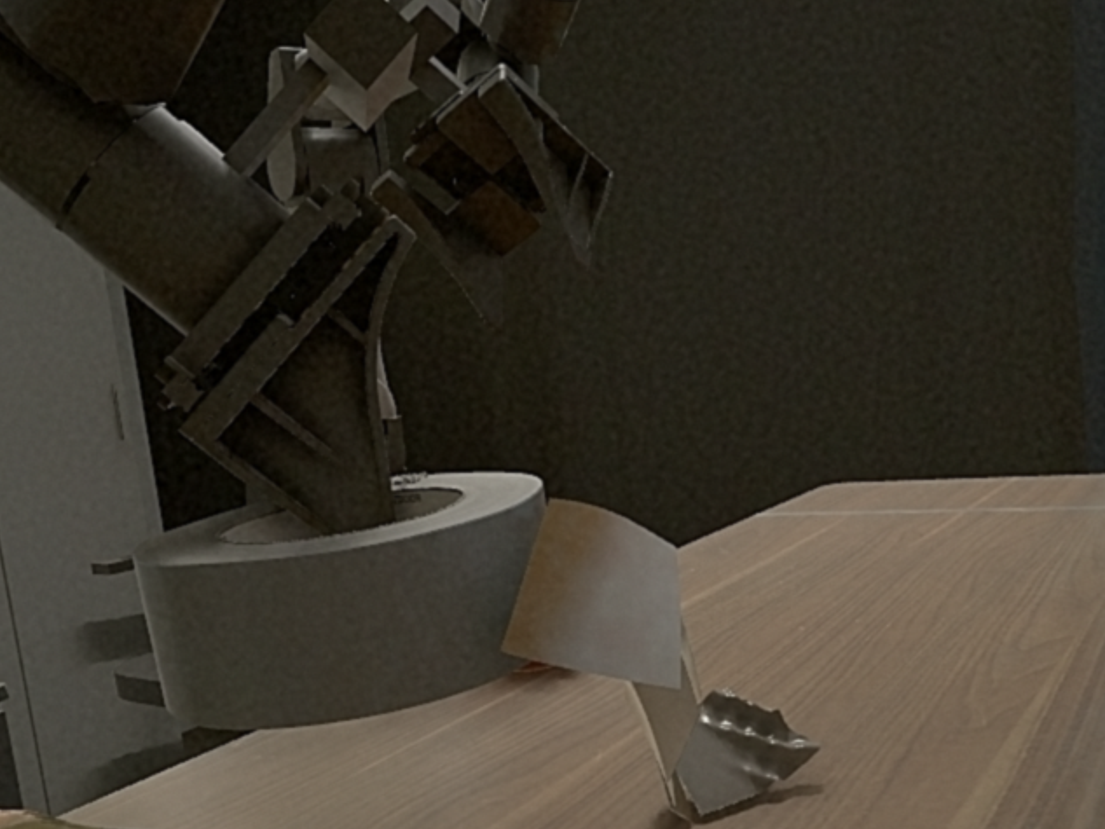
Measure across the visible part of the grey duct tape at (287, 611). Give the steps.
Real span ≈ 17.2 cm
Opposite edges: (132, 556), (694, 664)
Span in pixels = √((694 − 132)² + (664 − 556)²) = 572 px
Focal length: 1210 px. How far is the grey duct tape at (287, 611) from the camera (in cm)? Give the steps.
Depth = focal length × real span / span in pixels = 1210 × 17.2 / 572 = 36.4 cm
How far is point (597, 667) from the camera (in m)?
0.357
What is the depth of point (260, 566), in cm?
33.7
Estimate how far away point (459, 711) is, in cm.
66.4
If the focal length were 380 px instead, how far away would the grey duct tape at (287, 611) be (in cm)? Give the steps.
Depth = focal length × real span / span in pixels = 380 × 17.2 / 572 = 11.4 cm
